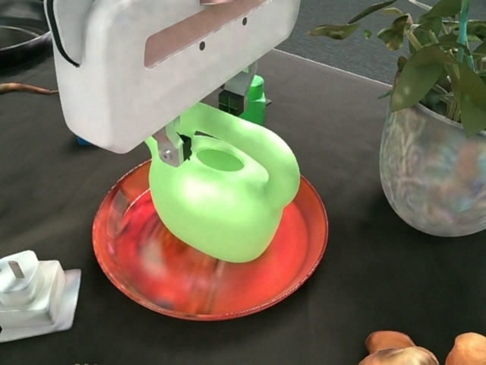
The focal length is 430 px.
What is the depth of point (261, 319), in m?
0.32
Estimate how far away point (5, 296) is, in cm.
28.5
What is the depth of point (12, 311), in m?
0.29
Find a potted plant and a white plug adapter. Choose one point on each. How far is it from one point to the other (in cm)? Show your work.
Potted plant: at (450, 169), depth ≈ 30.9 cm
White plug adapter: at (55, 290), depth ≈ 31.3 cm
Gap across the image ≈ 30.1 cm
Depth gap = 31.3 - 30.9 = 0.4 cm
Straight-line distance = √(gap across the image² + depth gap²) = √(30.1² + 0.4²) = 30.1 cm
